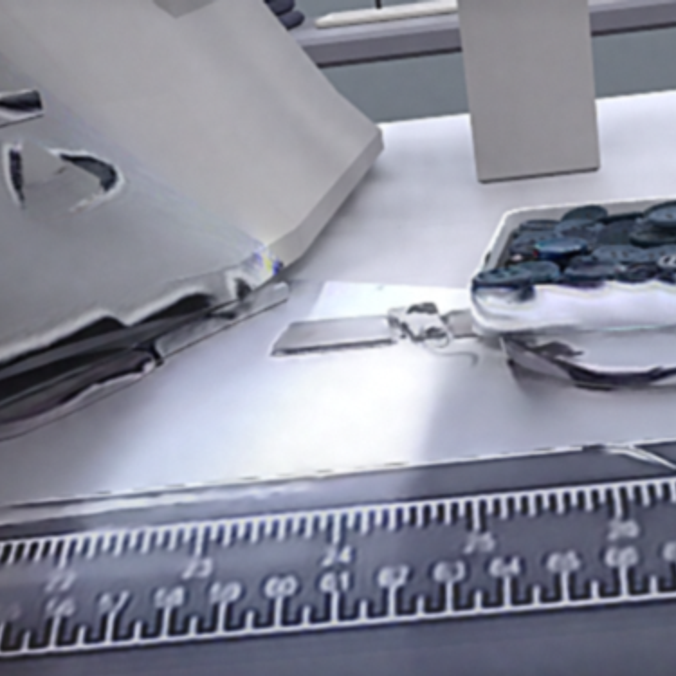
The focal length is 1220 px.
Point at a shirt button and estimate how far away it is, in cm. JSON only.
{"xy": [559, 247], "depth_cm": 30.9}
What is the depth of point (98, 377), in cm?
30.0
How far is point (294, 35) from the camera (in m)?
1.727
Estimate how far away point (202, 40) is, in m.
0.433
